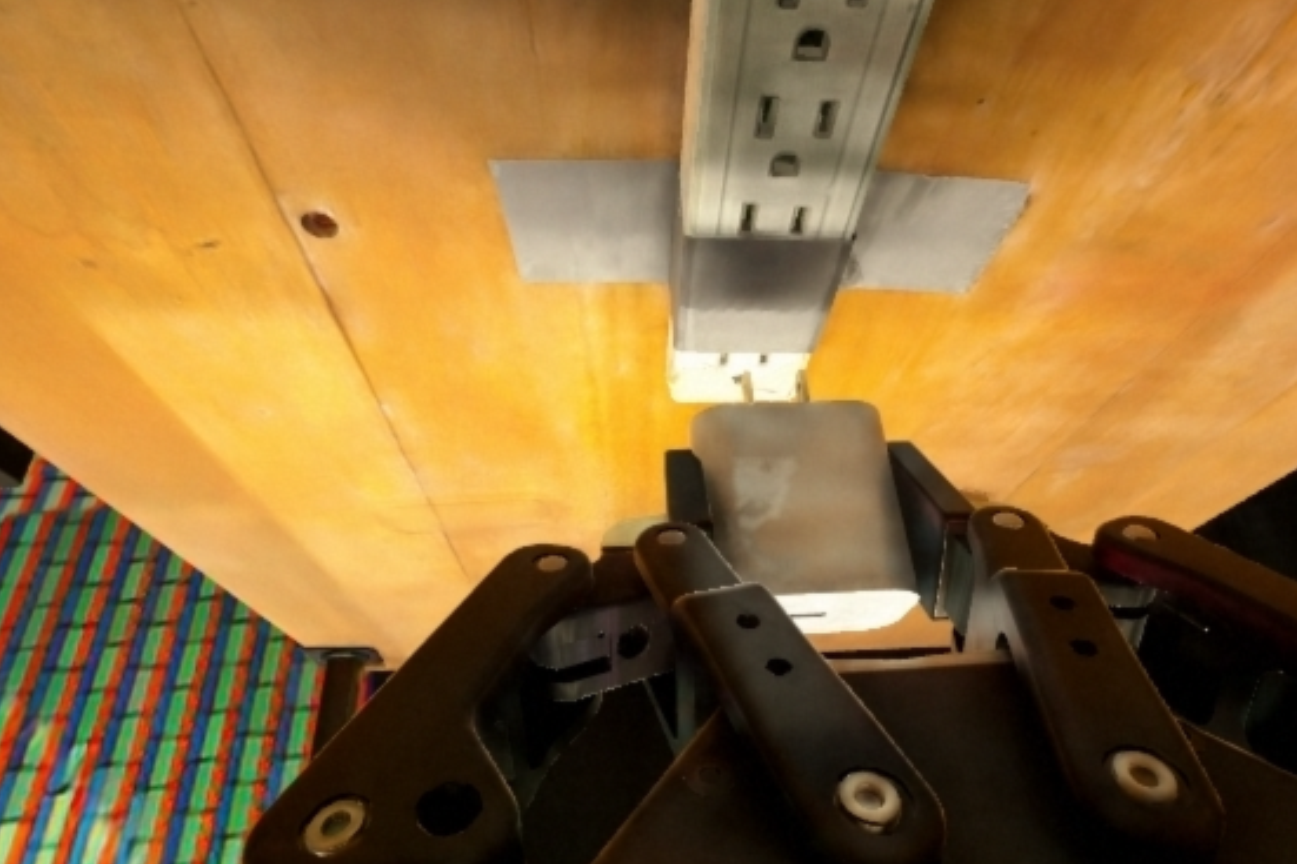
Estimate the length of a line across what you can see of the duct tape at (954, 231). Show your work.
Physical size: about 14.8 cm
Edge pixels: (513, 248), (981, 270)
Size in the image = sqrt((981 - 513)^2 + (270 - 248)^2) = 469 px
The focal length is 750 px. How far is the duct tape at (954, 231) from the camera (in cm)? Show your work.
Depth = focal length * physical size / size in the image = 750 * 14.8 / 469 = 23.7 cm
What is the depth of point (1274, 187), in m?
0.222
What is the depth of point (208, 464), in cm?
32.1
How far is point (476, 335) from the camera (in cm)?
25.7
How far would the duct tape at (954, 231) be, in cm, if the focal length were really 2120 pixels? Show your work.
Depth = focal length * physical size / size in the image = 2120 * 14.8 / 469 = 66.9 cm
